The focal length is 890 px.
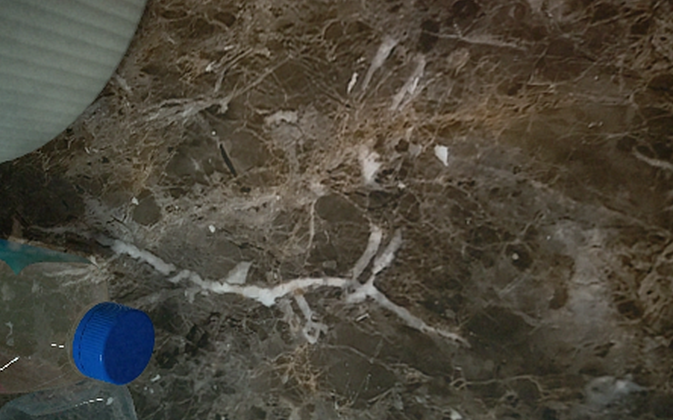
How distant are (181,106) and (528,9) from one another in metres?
0.160

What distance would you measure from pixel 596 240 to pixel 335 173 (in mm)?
106

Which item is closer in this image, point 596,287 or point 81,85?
point 596,287

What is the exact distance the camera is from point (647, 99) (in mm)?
297

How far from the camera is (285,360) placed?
35.9 centimetres

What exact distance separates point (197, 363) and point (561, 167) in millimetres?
174

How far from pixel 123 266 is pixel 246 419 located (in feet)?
0.308

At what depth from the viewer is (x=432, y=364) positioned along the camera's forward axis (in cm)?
32.8

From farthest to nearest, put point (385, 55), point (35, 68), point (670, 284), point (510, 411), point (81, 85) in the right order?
point (81, 85)
point (35, 68)
point (385, 55)
point (510, 411)
point (670, 284)

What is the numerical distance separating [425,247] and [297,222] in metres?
0.057

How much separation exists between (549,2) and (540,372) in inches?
5.15

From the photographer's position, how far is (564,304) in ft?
1.003

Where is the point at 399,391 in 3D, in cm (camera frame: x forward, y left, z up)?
(33.3, -2.4, -6.8)

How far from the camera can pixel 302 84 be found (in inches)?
14.37

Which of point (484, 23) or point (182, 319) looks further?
point (182, 319)

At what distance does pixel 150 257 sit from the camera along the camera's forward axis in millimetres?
397

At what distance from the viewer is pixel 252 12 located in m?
0.380

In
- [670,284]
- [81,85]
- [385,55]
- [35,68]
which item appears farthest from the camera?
[81,85]

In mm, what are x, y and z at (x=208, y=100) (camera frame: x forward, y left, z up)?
(388, 56, 48)

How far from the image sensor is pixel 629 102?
30.0 cm

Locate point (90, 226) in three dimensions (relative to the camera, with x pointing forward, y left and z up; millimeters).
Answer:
(417, 116, -8)

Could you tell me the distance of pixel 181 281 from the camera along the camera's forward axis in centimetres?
38.8

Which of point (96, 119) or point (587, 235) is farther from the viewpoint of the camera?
point (96, 119)
